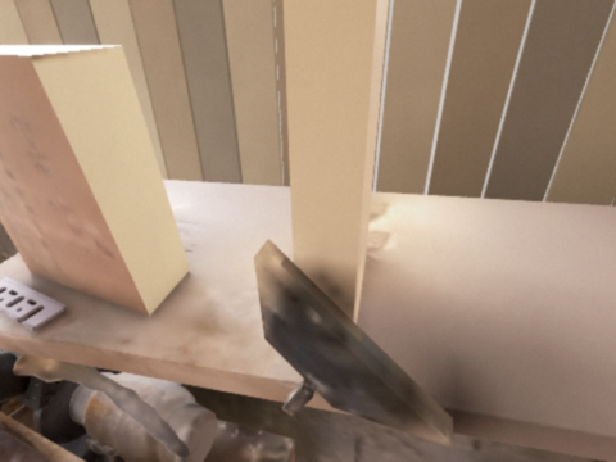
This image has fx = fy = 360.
Input: Please report the distance between the lens and the yellow wood block at 94,155. (in inches) Number only.
Output: 9
Input: Give the 3D distance separating the dark slab at 311,320 and the yellow wood block at 94,155. (in inches) Number only.
Output: 7
Input: Camera distance of pixel 383,214? (in inches) Number only.
Output: 18
Input: The dark slab at 311,320 is less than 10in from camera, true? True or false?
Output: true
Input: Tell me the distance between the camera and the grey slotted metal plate at 54,308. (in inches) Number only.
Output: 12
Input: Which is farther out, pixel 40,271 or pixel 583,353?
Output: pixel 40,271
Input: What distance separates pixel 583,353 from pixel 126,281? (in inches) Number only.
Output: 14
